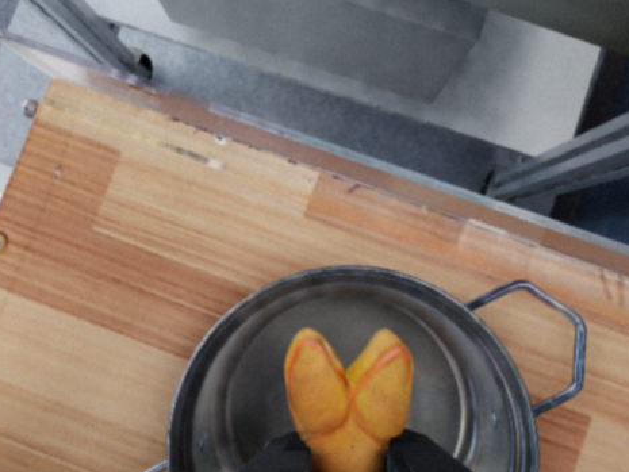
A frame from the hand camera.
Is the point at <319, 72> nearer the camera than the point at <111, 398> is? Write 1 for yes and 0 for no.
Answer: 0
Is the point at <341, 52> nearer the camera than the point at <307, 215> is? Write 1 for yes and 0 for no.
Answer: 0
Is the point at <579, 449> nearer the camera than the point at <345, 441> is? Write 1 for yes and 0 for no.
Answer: 0
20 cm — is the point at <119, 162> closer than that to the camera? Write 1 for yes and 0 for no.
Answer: 1
